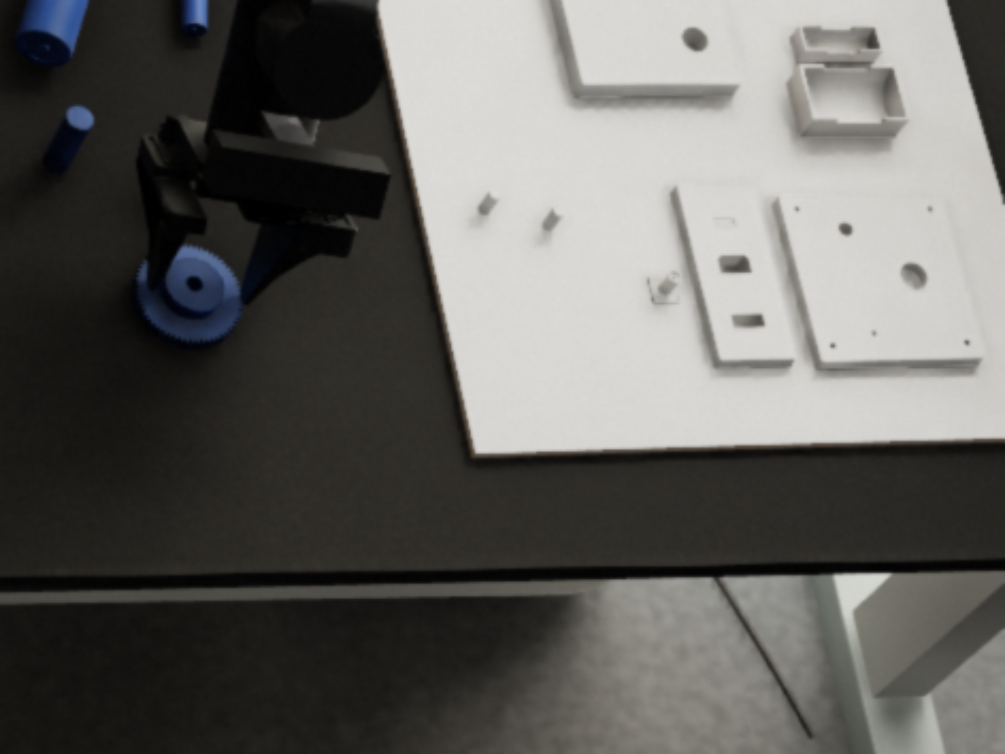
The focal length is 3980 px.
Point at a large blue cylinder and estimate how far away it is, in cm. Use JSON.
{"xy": [60, 3], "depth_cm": 221.5}
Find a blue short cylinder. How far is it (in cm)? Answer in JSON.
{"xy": [73, 124], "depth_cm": 216.4}
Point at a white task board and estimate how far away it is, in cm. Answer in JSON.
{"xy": [682, 133], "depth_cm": 235.3}
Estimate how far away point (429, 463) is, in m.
2.203
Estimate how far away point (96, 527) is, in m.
2.117
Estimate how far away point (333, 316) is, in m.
2.224
